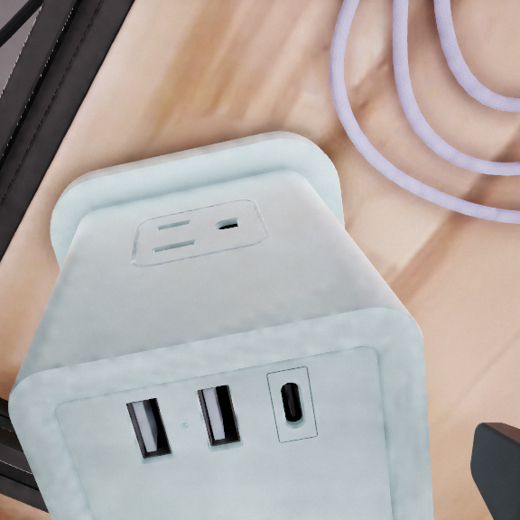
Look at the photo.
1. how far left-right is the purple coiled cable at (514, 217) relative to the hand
3.5 inches to the right
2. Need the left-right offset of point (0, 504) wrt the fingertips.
2.9 inches to the left
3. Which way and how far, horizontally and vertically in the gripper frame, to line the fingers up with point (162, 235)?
0.5 inches to the left, 1.3 inches up
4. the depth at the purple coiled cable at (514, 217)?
6.6 inches
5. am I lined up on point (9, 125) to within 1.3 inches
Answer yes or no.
no
